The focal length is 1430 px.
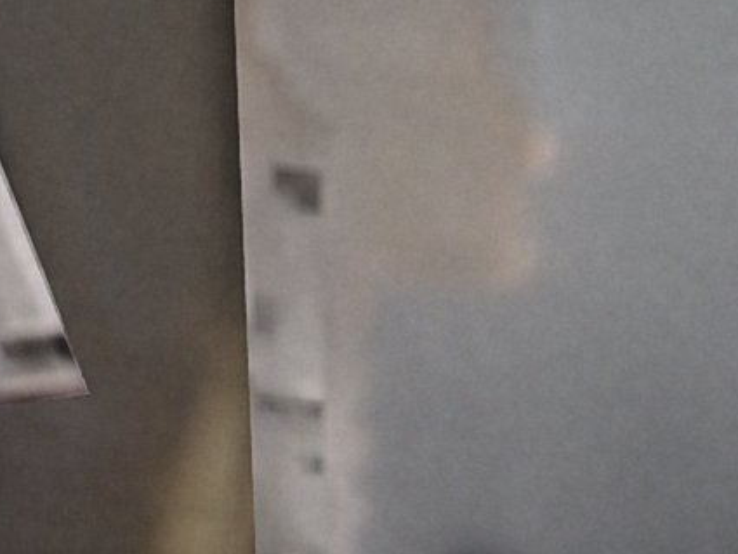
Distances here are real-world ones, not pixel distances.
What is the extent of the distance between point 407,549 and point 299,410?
14 millimetres

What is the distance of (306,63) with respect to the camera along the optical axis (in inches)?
3.51

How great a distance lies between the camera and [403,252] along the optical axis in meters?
0.095

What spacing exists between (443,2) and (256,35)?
0.012 meters

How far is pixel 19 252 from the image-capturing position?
100 millimetres

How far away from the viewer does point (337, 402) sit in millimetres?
102

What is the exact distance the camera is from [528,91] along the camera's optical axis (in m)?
0.088

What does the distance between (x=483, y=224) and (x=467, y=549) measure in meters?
0.028

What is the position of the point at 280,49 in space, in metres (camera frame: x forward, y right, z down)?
(0.089, -0.006, -0.014)

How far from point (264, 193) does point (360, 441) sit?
0.021 meters

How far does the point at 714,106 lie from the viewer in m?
0.088

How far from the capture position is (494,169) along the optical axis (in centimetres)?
9.1

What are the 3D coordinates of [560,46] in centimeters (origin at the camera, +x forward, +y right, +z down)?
(8.7, 1.2, -1.4)

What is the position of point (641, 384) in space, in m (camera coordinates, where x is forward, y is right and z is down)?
(0.099, 0.019, 0.007)

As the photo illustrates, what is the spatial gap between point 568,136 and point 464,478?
0.028 m

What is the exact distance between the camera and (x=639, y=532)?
0.105 meters

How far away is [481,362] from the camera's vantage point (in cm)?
9.9
